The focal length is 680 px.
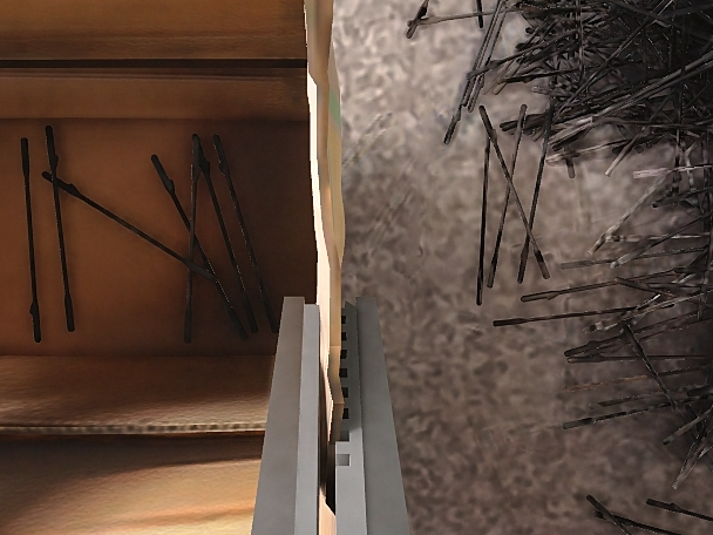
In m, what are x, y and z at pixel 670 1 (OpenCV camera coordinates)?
(0.189, -0.161, 0.413)

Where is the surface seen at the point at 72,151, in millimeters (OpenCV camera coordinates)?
(-163, -66, 380)

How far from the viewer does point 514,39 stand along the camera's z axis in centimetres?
43.0

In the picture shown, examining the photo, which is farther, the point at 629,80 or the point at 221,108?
the point at 629,80

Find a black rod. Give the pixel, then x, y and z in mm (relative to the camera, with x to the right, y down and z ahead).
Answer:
[206,174], at (-85, -53, 379)

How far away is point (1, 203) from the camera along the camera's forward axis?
0.382 metres

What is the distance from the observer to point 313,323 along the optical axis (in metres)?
0.116

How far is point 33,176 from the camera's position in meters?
0.381

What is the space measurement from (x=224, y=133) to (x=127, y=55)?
0.336 ft

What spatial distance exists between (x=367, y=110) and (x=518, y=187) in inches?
4.29

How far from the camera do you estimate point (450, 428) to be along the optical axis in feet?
1.490

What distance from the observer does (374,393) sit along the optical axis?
10.4 centimetres

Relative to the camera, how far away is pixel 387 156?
1.424ft

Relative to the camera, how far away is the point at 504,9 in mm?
425

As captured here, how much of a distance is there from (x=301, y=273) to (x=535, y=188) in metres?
0.161

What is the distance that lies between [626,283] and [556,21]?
171 millimetres

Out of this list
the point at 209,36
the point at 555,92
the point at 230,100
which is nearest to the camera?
the point at 209,36
